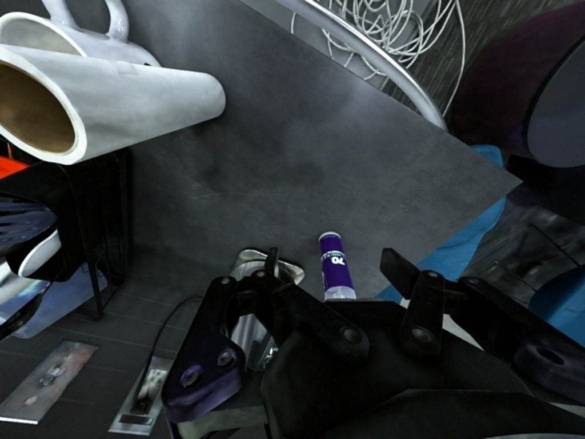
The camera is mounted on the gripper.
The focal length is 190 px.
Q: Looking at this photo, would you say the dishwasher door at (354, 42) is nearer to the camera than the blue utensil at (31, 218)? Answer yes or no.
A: no
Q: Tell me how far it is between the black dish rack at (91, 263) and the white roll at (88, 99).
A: Straight line: 309mm.
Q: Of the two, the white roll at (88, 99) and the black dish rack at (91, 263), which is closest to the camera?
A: The white roll is nearer the lens.
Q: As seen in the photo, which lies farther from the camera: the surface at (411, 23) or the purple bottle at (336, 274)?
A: Probably the surface at (411, 23).
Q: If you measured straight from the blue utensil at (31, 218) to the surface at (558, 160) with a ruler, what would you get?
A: Straight line: 1397mm.
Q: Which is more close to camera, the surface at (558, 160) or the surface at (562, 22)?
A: the surface at (562, 22)
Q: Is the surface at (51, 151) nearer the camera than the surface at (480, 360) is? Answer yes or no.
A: no
